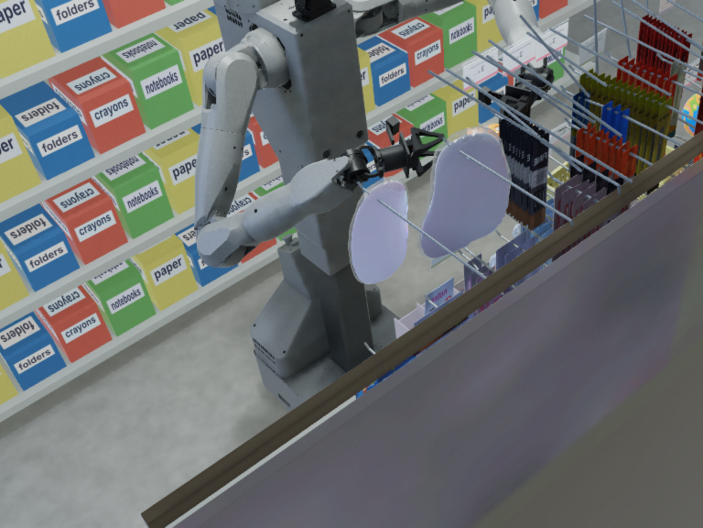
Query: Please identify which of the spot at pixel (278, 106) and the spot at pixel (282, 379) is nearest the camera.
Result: The spot at pixel (278, 106)
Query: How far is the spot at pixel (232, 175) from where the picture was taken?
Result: Roughly 228 cm
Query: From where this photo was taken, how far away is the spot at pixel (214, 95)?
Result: Roughly 229 cm
